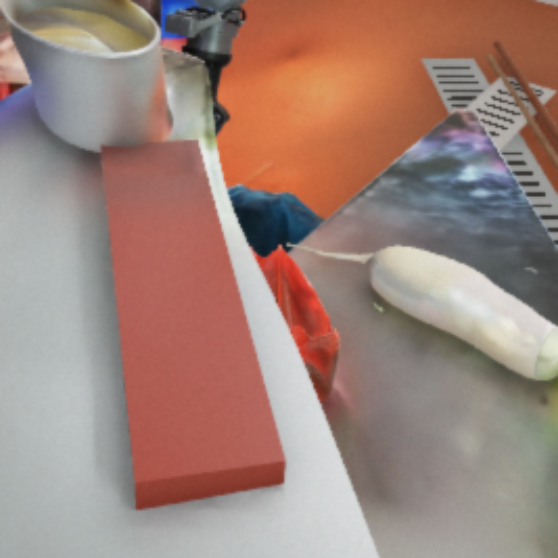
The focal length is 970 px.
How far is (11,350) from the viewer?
0.46 meters

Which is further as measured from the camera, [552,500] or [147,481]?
[552,500]

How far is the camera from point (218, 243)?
0.51 meters

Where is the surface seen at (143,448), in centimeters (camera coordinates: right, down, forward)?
(-5.2, 6.4, 39.1)

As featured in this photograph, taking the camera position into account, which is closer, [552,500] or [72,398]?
[72,398]

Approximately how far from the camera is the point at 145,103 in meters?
0.56

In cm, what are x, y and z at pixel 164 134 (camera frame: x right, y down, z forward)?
(-7.1, -8.9, 59.7)

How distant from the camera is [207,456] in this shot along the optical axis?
1.279ft

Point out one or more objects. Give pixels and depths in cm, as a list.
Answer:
- red board [151,216]: 52.1 cm

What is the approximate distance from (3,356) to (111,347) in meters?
0.05

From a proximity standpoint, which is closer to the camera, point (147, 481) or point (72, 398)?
point (147, 481)

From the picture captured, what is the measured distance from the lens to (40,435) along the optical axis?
416 mm

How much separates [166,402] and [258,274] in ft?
0.36

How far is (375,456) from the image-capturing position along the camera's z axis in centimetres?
90.7

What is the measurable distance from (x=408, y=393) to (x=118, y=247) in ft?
1.75

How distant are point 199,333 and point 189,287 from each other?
3.4cm

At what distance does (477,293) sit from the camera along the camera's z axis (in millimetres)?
987

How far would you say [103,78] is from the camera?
0.54 metres
